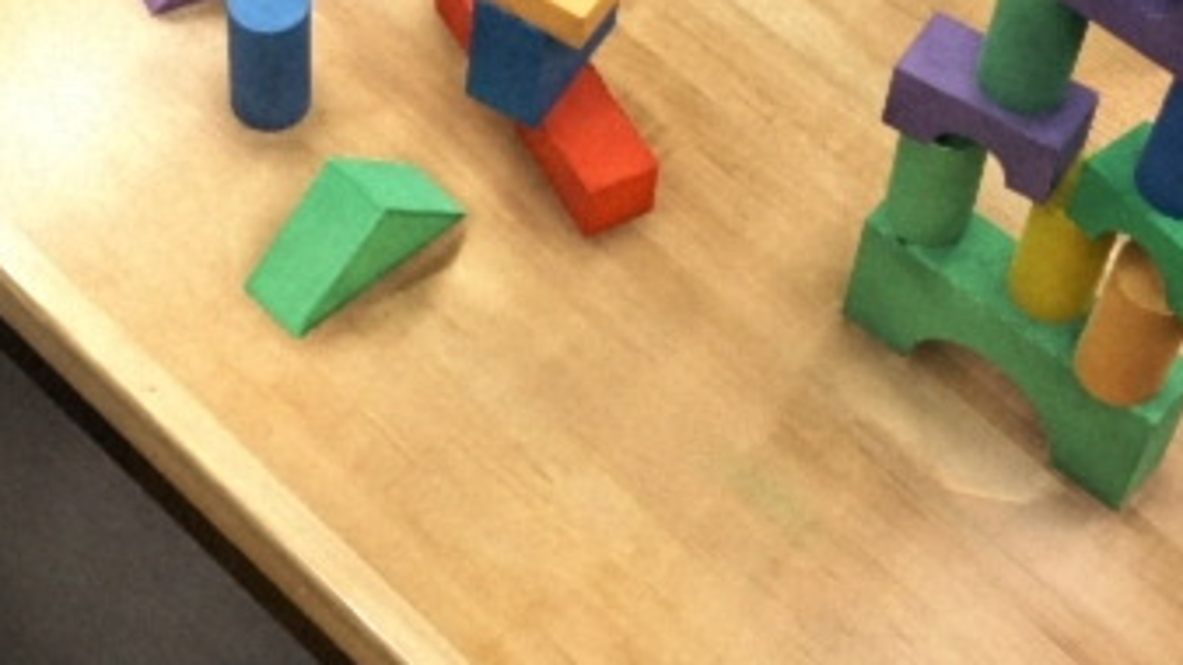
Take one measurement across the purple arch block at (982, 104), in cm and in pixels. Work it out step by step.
Real size ≈ 8.2 cm
Endpoints: (899, 61), (1078, 153)
Apparent size = √((1078 - 899)² + (153 - 61)²) = 201 px
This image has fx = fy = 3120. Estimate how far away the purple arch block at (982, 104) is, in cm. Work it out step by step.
Distance from the camera = focal length × real size / apparent size = 3120 × 8.2 / 201 = 127.3 cm
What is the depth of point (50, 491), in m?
2.421
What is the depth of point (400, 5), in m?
1.509
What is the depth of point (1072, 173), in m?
1.278
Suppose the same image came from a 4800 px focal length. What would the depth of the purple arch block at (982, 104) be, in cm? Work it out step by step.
Distance from the camera = focal length × real size / apparent size = 4800 × 8.2 / 201 = 195.8 cm
